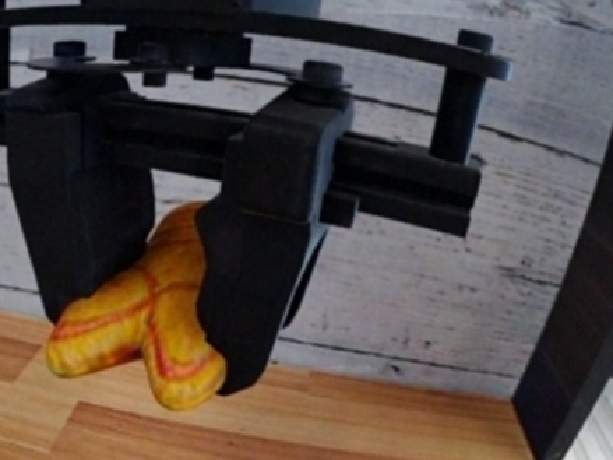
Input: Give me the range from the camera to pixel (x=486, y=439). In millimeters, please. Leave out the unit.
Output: 204
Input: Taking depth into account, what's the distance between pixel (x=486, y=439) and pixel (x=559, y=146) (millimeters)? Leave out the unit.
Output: 126
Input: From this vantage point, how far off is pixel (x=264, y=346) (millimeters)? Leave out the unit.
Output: 85
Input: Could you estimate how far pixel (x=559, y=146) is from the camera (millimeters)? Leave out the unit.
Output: 191
